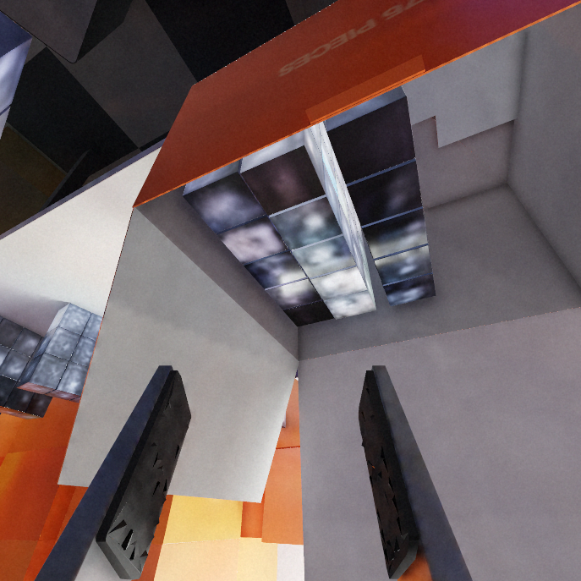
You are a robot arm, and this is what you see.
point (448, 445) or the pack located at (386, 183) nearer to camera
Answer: the pack located at (386, 183)
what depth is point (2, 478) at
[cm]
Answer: 74.0 cm
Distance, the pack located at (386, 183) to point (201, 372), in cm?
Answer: 17.3 cm
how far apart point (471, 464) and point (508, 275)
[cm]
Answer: 17.1 cm
